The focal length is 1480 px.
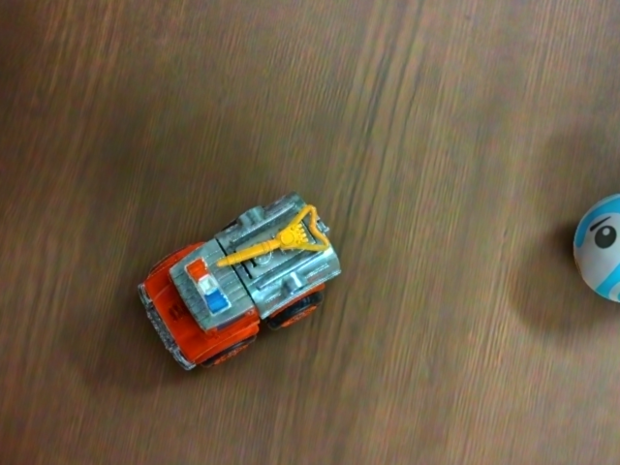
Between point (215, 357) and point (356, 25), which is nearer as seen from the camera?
point (215, 357)

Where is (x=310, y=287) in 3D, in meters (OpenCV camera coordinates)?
(0.000, 0.029, 0.769)

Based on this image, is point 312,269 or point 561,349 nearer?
point 312,269

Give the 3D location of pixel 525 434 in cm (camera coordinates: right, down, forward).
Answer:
(11.7, 11.0, 80.1)

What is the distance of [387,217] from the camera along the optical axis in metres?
0.822

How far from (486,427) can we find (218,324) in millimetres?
166

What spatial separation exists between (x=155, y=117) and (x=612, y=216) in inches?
10.14

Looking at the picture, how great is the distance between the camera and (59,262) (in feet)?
2.659

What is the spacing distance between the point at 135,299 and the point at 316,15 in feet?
0.630

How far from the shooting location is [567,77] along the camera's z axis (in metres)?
0.842

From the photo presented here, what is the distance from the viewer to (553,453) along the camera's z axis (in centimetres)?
80.0

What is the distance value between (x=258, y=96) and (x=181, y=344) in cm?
15.5

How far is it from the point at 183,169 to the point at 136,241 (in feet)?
0.159

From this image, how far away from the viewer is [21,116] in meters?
0.826

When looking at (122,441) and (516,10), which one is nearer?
(122,441)

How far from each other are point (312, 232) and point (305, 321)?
0.082 m

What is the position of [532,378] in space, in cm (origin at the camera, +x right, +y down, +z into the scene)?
(12.2, 8.0, 80.8)

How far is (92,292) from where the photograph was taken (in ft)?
2.650

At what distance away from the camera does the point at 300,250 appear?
2.455ft

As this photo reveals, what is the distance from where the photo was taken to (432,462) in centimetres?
79.7

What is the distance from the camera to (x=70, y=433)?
2.600 ft
